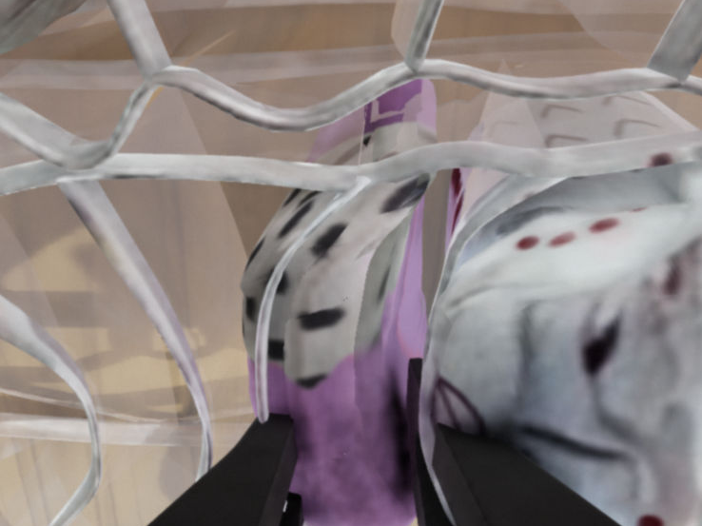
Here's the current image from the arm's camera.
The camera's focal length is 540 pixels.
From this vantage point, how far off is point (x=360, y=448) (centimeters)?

Somewhere near 9.6 centimeters.

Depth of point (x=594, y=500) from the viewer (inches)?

Looks like 3.1 inches.

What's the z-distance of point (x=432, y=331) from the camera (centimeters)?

Point (x=432, y=331) sits about 8.1 centimeters away.

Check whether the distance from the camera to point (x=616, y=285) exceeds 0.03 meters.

yes

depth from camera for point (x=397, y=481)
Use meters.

Approximately 0.104 meters.

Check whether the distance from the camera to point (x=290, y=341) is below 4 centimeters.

no

